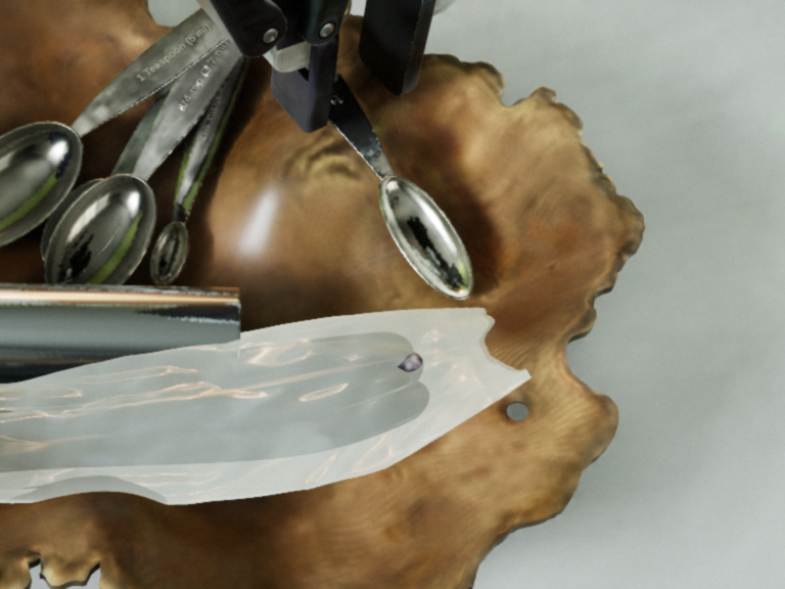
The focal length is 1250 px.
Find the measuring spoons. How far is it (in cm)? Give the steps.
Location: (81, 224)
Endpoints: (76, 119), (176, 278)
Size in the image = √((176 - 76)² + (278 - 119)²) = 188 px
Physical size ≈ 5.7 cm
Distance from the camera = focal length × physical size / size in the image = 1250 × 5.7 / 188 = 37.9 cm
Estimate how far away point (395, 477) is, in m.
0.32
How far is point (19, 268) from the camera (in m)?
0.37
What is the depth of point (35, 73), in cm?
39.8
